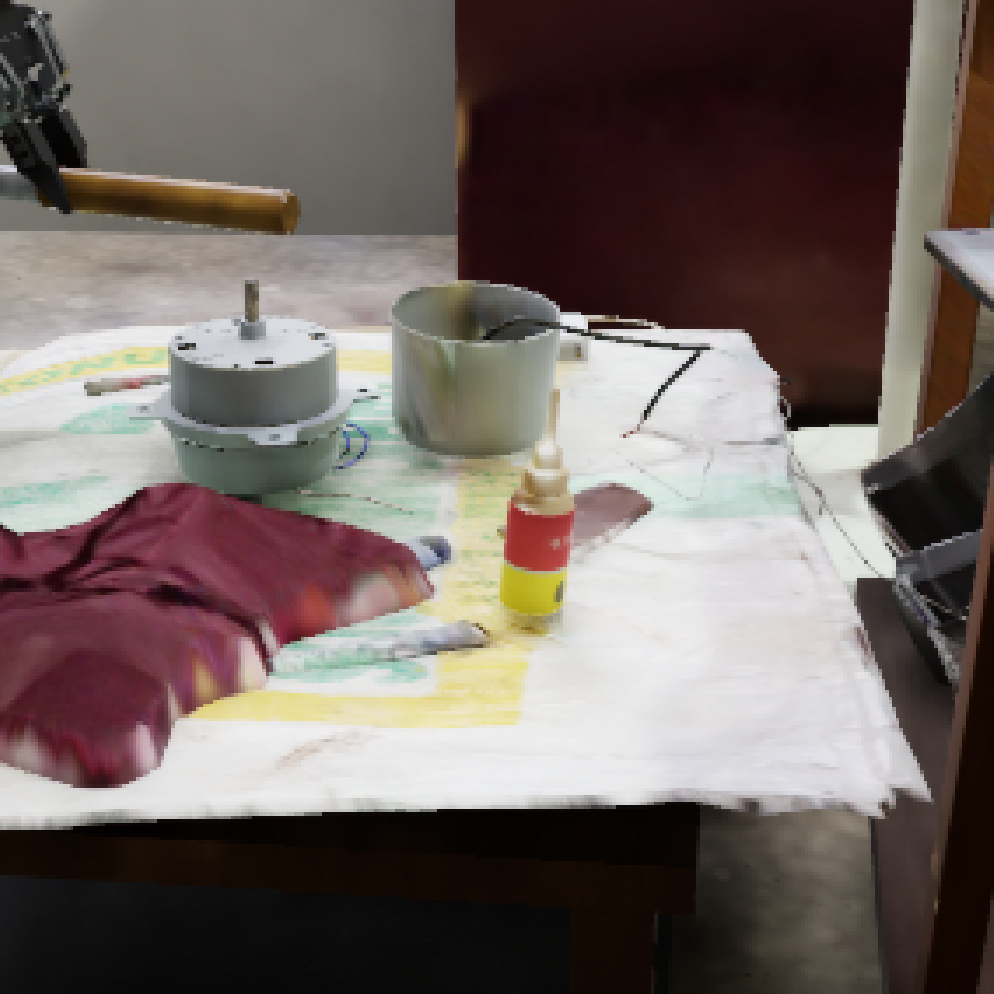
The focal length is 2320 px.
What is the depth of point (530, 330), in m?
1.520
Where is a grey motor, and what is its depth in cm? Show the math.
Pixel: (229, 365)
Opposite edges: (168, 371), (339, 371)
Size in the image = 339 - 168 = 171 px
Real size ≈ 10.2 cm
Depth = focal length × real size / size in the image = 2320 × 10.2 / 171 = 138.4 cm
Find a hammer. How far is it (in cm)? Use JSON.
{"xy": [187, 204], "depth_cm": 137.7}
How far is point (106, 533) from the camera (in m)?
1.236
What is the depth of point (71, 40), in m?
2.993
